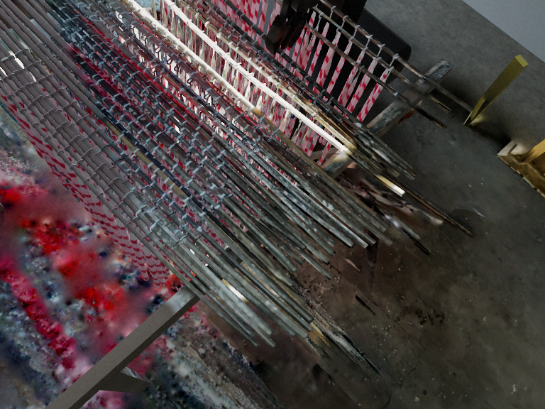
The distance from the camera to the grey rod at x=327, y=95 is 92 cm.
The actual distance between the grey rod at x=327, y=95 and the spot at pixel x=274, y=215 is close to 33 cm.
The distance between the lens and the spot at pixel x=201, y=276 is 70 cm.
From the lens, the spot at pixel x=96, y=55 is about 88 cm away.
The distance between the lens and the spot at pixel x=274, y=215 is 77 cm.
